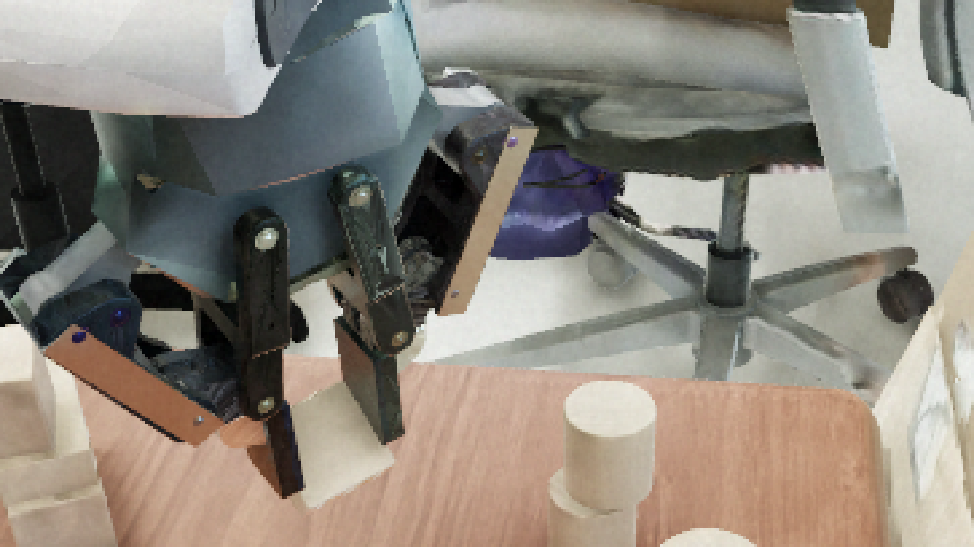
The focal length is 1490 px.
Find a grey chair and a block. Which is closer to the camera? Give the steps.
Grey chair: pixel (615, 63), depth ≈ 125.4 cm
Block: pixel (344, 462), depth ≈ 43.3 cm
Compare the depths: 43.3 < 125.4
Answer: block
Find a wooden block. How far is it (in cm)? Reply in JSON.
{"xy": [41, 470], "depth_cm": 46.2}
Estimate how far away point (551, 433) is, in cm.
54.7
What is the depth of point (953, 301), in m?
0.56
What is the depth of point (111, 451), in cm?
53.2
